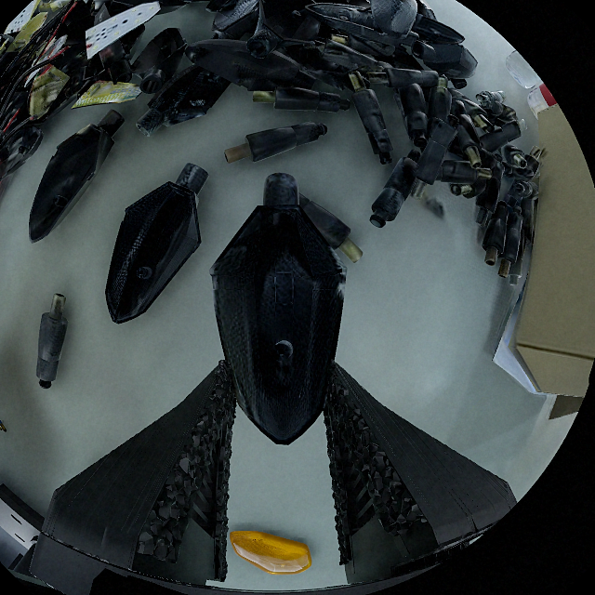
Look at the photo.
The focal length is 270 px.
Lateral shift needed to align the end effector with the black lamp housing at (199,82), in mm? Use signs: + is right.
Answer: -52
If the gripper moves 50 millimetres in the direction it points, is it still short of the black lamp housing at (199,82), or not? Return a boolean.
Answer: true
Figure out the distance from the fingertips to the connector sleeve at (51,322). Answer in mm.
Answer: 147
